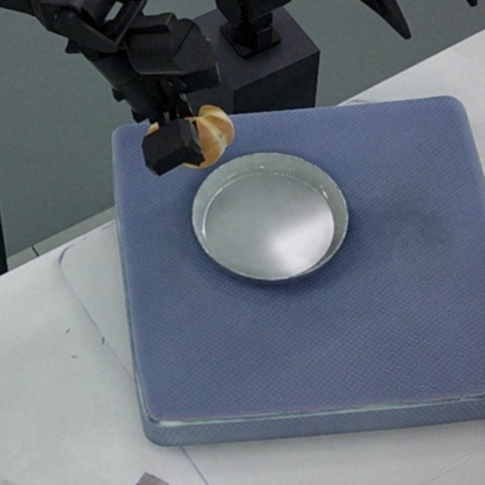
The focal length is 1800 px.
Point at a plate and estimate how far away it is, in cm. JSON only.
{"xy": [292, 218], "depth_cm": 210.5}
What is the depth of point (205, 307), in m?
2.042
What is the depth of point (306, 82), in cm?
252.2
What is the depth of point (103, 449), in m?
2.001
